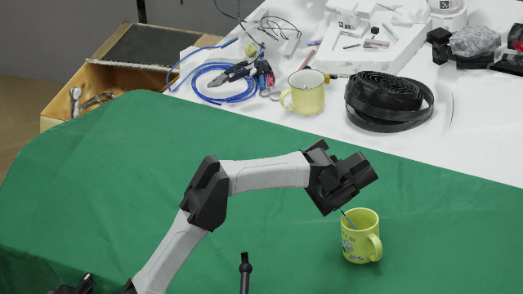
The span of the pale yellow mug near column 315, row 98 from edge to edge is 0.11 m.
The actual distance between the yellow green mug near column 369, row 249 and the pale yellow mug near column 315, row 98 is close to 0.66 m.
